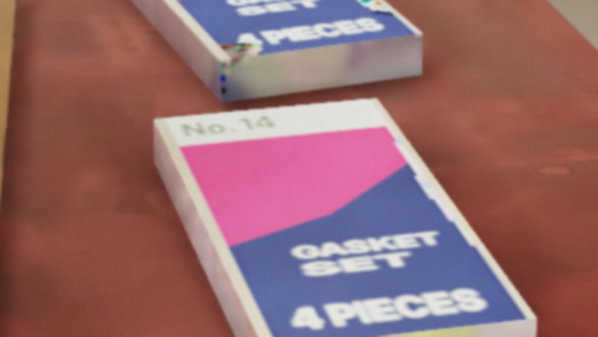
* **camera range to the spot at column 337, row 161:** 95.9 cm.
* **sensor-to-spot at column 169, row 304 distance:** 89.2 cm.
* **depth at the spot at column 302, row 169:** 95.3 cm.
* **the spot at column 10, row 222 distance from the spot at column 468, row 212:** 18.3 cm.
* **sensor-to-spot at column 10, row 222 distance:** 95.9 cm.
